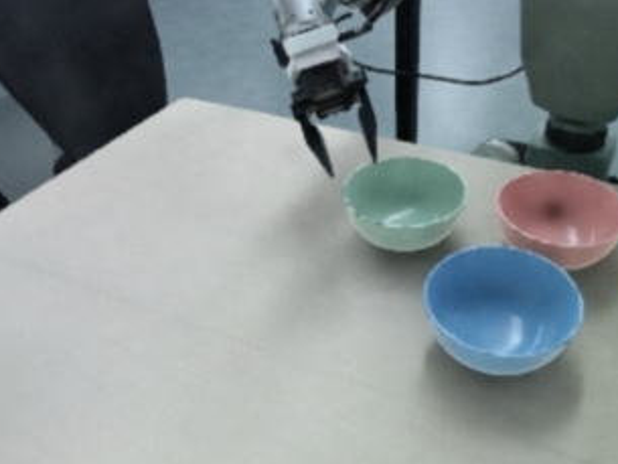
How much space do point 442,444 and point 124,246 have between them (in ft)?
1.369

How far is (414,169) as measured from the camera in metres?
0.618

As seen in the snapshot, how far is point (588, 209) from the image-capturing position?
55.4cm

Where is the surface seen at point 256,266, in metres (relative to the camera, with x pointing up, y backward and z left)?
(-0.038, -0.582, 0.054)

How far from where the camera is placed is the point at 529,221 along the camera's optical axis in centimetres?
57.4

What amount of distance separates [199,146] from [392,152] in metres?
0.271

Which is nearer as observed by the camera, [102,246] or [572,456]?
[572,456]

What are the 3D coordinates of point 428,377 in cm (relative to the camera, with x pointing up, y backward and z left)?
(-12.6, -44.0, -10.3)

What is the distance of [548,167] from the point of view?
32.29 inches

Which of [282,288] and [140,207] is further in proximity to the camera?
[140,207]

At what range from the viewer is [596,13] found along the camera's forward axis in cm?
62.9

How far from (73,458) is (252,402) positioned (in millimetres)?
138

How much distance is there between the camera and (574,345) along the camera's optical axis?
0.446m

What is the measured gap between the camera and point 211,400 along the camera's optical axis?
0.452m

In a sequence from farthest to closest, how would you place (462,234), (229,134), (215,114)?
(215,114)
(229,134)
(462,234)

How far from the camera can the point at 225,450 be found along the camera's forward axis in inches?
16.24

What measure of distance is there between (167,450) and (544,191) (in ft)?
1.504
